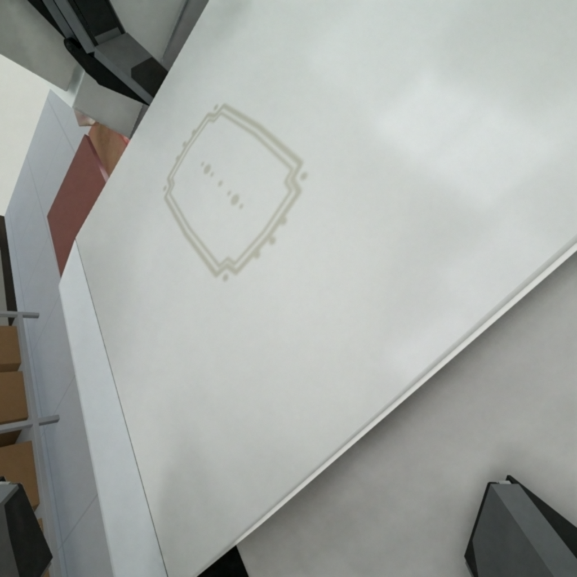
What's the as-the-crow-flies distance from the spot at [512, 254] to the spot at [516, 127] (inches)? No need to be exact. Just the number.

1

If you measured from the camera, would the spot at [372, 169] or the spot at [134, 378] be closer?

spot at [372, 169]

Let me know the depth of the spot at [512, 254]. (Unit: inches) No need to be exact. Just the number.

2

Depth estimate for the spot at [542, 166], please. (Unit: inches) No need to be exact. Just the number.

2

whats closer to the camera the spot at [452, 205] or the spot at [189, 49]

spot at [452, 205]

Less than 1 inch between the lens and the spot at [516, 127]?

no

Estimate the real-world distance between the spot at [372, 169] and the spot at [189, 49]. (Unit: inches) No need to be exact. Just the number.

5

